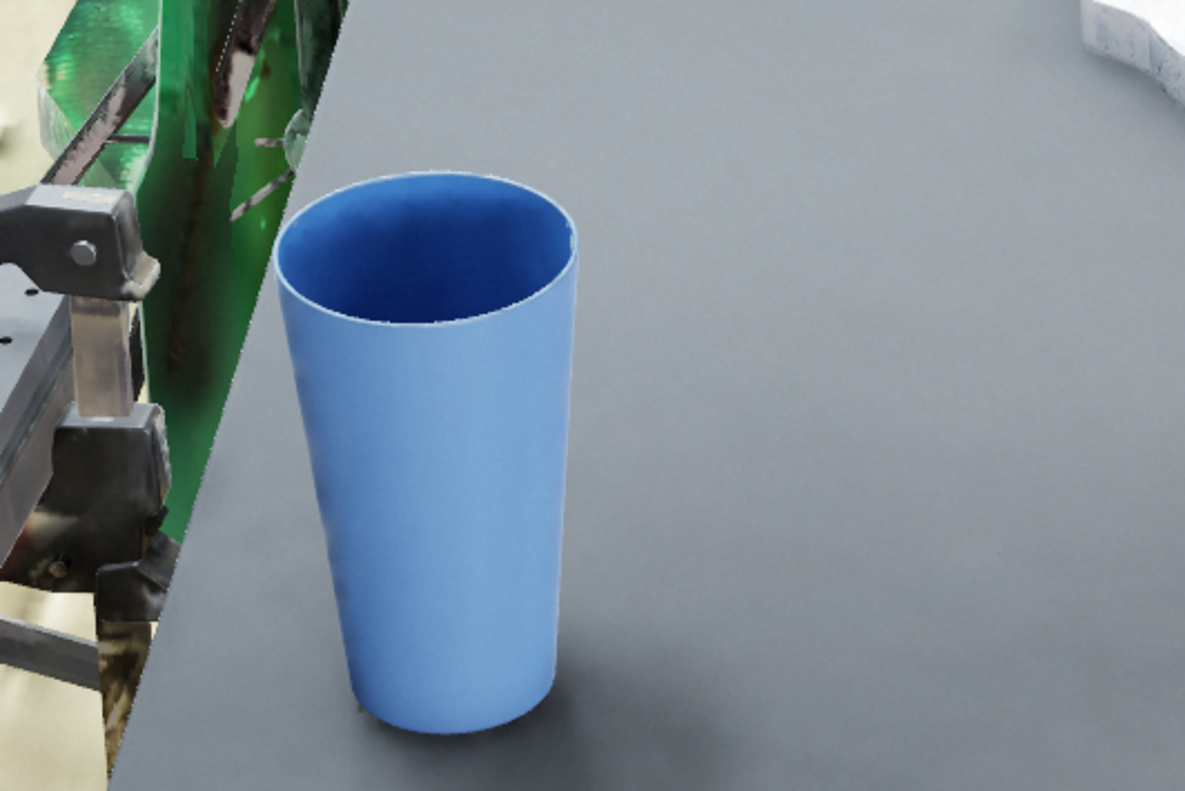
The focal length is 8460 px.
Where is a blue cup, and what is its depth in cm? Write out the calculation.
Position in the image: (368, 272)
Opposite edges: (425, 171), (425, 732)
Size in the image = 732 - 171 = 561 px
Actual size ≈ 16.4 cm
Depth = focal length × actual size / size in the image = 8460 × 16.4 / 561 = 247.3 cm
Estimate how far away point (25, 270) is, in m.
2.563
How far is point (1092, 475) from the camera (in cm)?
259.4
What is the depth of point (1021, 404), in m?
2.631
